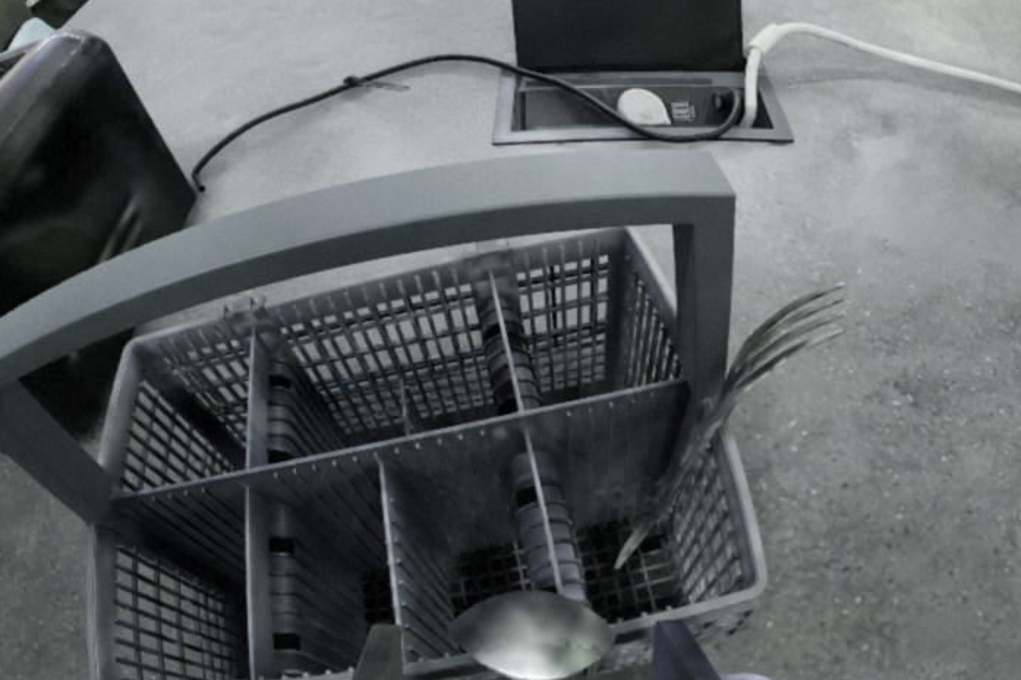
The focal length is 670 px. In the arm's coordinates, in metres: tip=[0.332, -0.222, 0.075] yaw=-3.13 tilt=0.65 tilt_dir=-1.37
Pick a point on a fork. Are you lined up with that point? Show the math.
Fork: at (749, 349)
Where the gripper would land if it went straight down: (531, 657)
Offset right in the image ~ 0.066 m
Offset up in the image ~ 0.071 m
Image right, in the arm's axes = (cos(yaw), sin(yaw)) = (cos(-3.13), sin(-3.13)) = (-1.000, -0.012)
Image up, in the arm's axes = (-sin(yaw), cos(yaw)) = (0.012, -1.000)
Move = offset right * image right + offset up * image up = 0.066 * (-1.000, -0.012) + 0.071 * (0.012, -1.000) = (-0.065, -0.072) m
Goal = tip + move = (0.332, -0.222) + (-0.065, -0.072) = (0.267, -0.294) m
Length of the move = sqrt((-0.065)**2 + (-0.072)**2) = 0.097 m
Lined up (within 0.02 m)? 0.097 >= 0.02, so no
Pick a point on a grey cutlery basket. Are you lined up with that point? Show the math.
Grey cutlery basket: at (526, 465)
Where the gripper would land if it went straight down: (531, 657)
Offset right in the image ~ -0.001 m
Offset up in the image ~ 0.070 m
Image right, in the arm's axes = (cos(yaw), sin(yaw)) = (cos(-3.13), sin(-3.13)) = (-1.000, -0.012)
Image up, in the arm's axes = (-sin(yaw), cos(yaw)) = (0.012, -1.000)
Move = offset right * image right + offset up * image up = -0.001 * (-1.000, -0.012) + 0.070 * (0.012, -1.000) = (0.002, -0.070) m
Goal = tip + move = (0.332, -0.222) + (0.002, -0.070) = (0.334, -0.292) m
Length of the move = sqrt(0.002**2 + (-0.070)**2) = 0.070 m
Lined up (within 0.02 m)? 0.070 >= 0.02, so no
